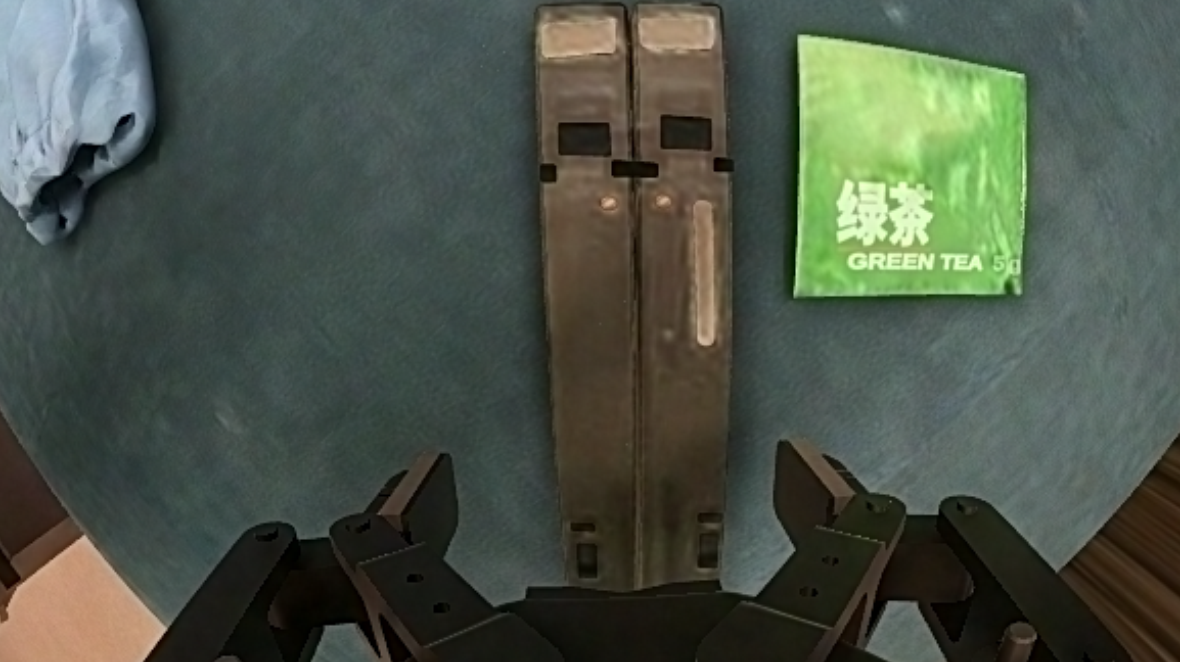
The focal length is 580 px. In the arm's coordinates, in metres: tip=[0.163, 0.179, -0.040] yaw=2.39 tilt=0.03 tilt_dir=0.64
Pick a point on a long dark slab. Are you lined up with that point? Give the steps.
Long dark slab: pixel (626, 526)
Going straight down, the gripper lands at: (613, 429)
Error right in the image ≈ 0.004 m
Error up in the image ≈ -0.036 m
Image right, in the arm's axes = (cos(yaw), sin(yaw)) = (cos(2.39), sin(2.39)) = (-0.731, 0.683)
Image up, in the arm's axes = (-sin(yaw), cos(yaw)) = (-0.683, -0.731)
Move = error right × image right + error up × image up = 0.004 × (-0.731, 0.683) + (-0.036) × (-0.683, -0.731) = (0.022, 0.029) m
Target = tip + move = (0.163, 0.179) + (0.022, 0.029) = (0.185, 0.208) m
Length of the move = √(0.022² + 0.029²) = 0.036 m
Lined up (within 0.02 m)? 0.036 ≥ 0.02, so no
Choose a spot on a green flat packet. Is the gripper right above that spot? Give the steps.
Green flat packet: pixel (915, 121)
Going straight down, the gripper lands at: (613, 429)
Error right in the image ≈ 0.106 m
Error up in the image ≈ 0.099 m
Image right, in the arm's axes = (cos(yaw), sin(yaw)) = (cos(2.39), sin(2.39)) = (-0.731, 0.683)
Image up, in the arm's axes = (-sin(yaw), cos(yaw)) = (-0.683, -0.731)
Move = error right × image right + error up × image up = 0.106 × (-0.731, 0.683) + 0.099 × (-0.683, -0.731) = (-0.145, 0.000) m
Target = tip + move = (0.163, 0.179) + (-0.145, 0.000) = (0.018, 0.179) m
Length of the move = √((-0.145)² + 0.000²) = 0.145 m
Lined up (within 0.02 m)? 0.145 ≥ 0.02, so no
